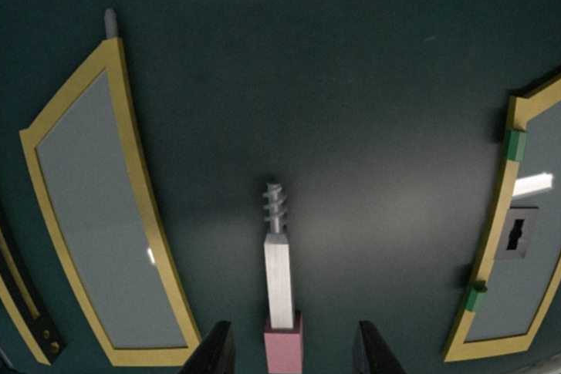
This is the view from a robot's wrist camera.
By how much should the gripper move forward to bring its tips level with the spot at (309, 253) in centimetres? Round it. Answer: Approx. 5 cm.
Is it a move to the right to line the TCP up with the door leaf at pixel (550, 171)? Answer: Yes.
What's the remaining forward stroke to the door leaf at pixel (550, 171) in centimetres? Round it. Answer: Approx. 5 cm.
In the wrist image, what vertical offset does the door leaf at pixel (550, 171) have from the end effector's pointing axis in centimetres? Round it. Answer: Up: 3 cm.
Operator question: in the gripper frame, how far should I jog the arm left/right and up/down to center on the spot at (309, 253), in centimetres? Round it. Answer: Right: 1 cm / down: 1 cm.
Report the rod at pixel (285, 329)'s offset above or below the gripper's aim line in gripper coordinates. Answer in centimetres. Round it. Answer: Down: 4 cm.
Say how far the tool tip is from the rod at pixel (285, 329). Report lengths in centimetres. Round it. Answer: Approx. 6 cm.
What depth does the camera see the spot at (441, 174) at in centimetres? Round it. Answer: Approx. 13 cm.
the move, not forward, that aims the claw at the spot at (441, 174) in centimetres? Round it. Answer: Right: 6 cm / up: 3 cm.
